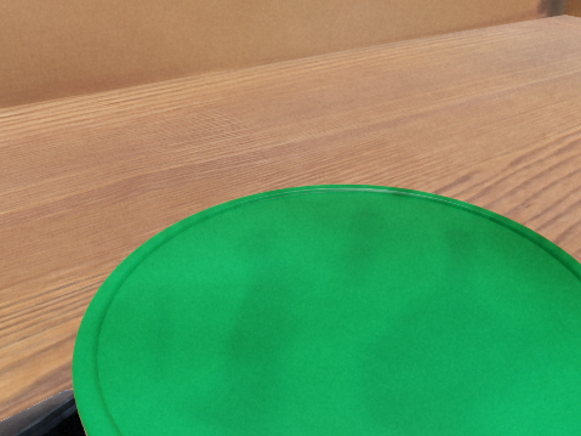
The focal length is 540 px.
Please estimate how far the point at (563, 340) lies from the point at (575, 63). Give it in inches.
20.7 inches
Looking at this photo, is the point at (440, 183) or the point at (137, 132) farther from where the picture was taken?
the point at (137, 132)
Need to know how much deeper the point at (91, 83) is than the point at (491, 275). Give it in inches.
13.7 inches
